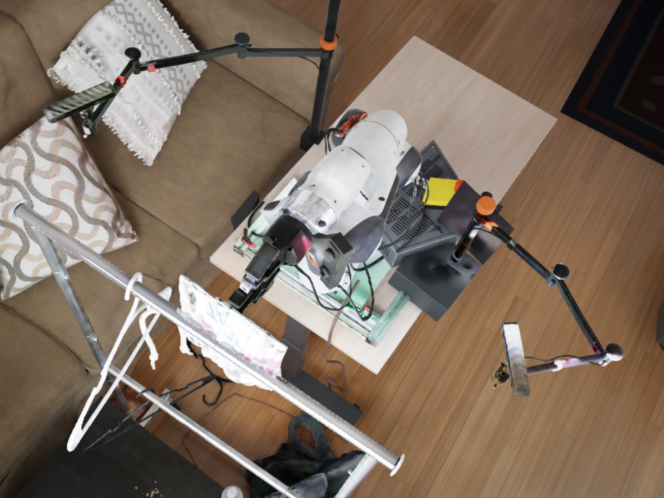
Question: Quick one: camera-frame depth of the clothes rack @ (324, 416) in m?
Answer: 1.19

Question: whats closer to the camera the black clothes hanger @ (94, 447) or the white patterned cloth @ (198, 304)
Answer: white patterned cloth

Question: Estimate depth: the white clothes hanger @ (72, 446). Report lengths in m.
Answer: 1.24

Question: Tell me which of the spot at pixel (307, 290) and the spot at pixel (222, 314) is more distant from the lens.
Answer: spot at pixel (307, 290)

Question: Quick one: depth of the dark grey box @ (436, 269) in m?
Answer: 2.26

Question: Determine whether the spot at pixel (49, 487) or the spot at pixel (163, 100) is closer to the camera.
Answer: spot at pixel (49, 487)

